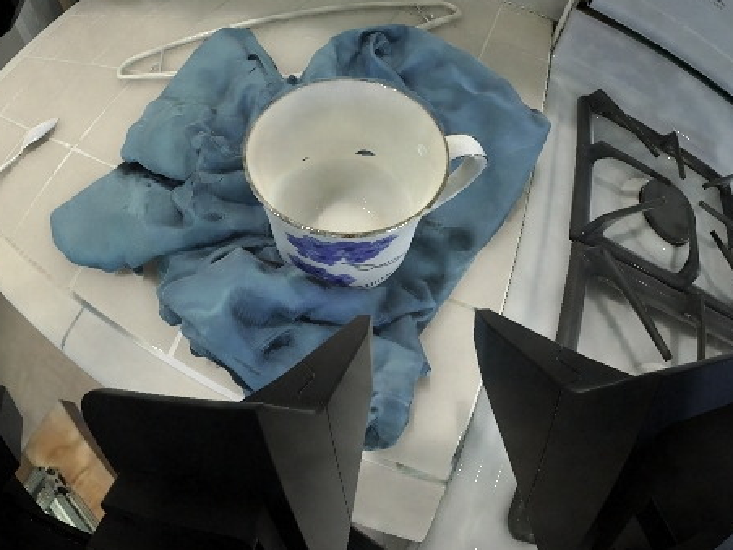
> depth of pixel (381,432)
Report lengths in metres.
0.187 m
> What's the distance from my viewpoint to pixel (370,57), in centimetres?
29.6 cm
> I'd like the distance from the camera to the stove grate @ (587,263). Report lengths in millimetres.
264 mm
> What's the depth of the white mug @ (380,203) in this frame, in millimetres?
250 mm
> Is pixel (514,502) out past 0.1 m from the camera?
yep
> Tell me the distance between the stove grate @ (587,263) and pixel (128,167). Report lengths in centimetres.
37.2 cm
